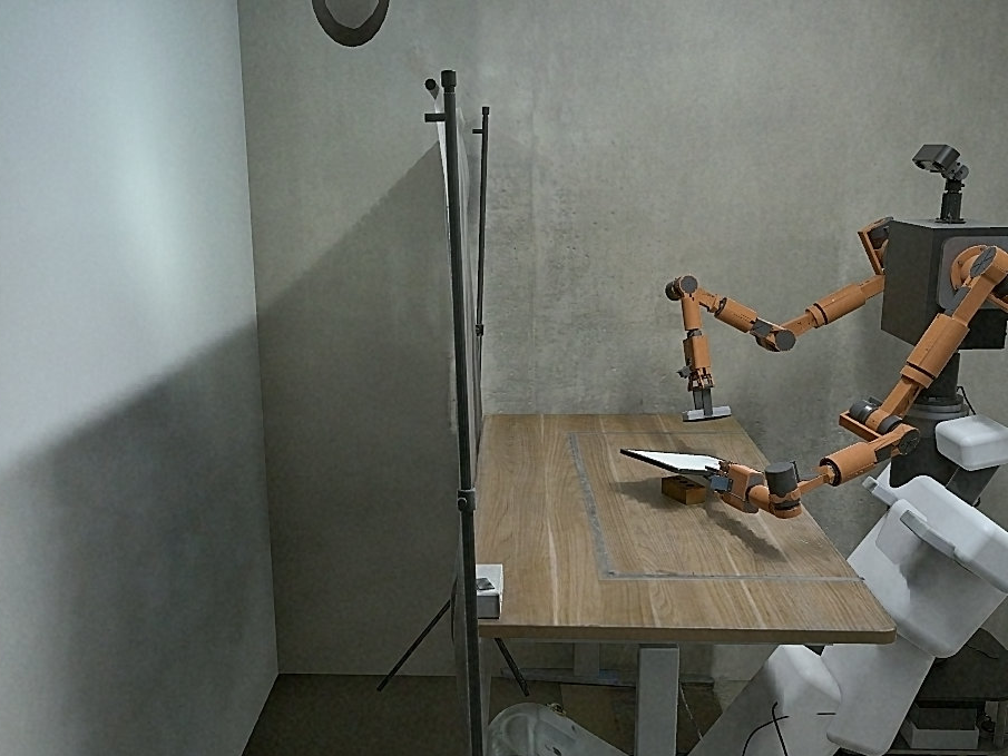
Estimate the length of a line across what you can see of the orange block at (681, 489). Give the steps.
Real span ≈ 11.4 cm
Edge pixels: (661, 479), (704, 500)
Span in pixels = √((704 − 661)² + (500 − 479)²) = 48 px
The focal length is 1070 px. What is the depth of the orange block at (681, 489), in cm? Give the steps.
Depth = focal length × real span / span in pixels = 1070 × 11.4 / 48 = 254.1 cm
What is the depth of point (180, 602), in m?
2.50
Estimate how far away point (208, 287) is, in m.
2.73
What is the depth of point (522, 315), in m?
3.17
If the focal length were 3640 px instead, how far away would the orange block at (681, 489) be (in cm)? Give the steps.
Depth = focal length × real span / span in pixels = 3640 × 11.4 / 48 = 864.5 cm
